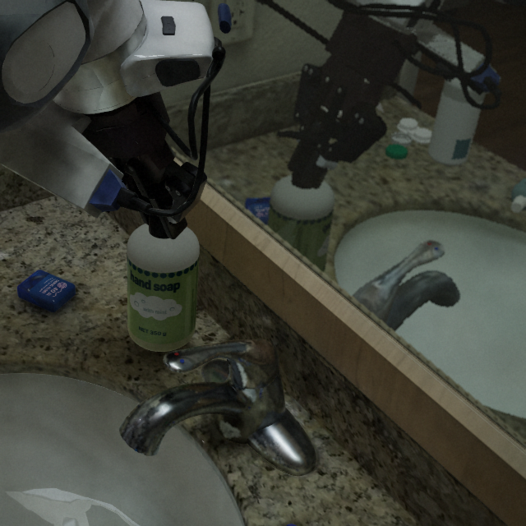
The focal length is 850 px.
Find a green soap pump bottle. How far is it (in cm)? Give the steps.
Position in the image: (160, 310)
Endpoints: (127, 287), (197, 287)
Size in pixels = 197 − 127 = 70 px
Real size ≈ 6.6 cm
Depth = focal length × real size ÷ size in pixels = 850 × 6.6 ÷ 70 = 80.1 cm
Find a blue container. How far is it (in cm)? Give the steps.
Position in the image: (53, 296)
Endpoints: (23, 280), (68, 300)
Size in pixels = √((68 − 23)² + (300 − 280)²) = 49 px
Real size ≈ 5.3 cm
Depth = focal length × real size ÷ size in pixels = 850 × 5.3 ÷ 49 = 91.9 cm
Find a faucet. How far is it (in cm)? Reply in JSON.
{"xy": [244, 363], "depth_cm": 72.3}
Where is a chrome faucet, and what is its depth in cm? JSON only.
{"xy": [275, 431], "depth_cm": 76.9}
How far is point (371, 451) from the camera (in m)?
0.749
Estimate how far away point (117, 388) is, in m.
0.835
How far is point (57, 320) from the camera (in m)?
0.891
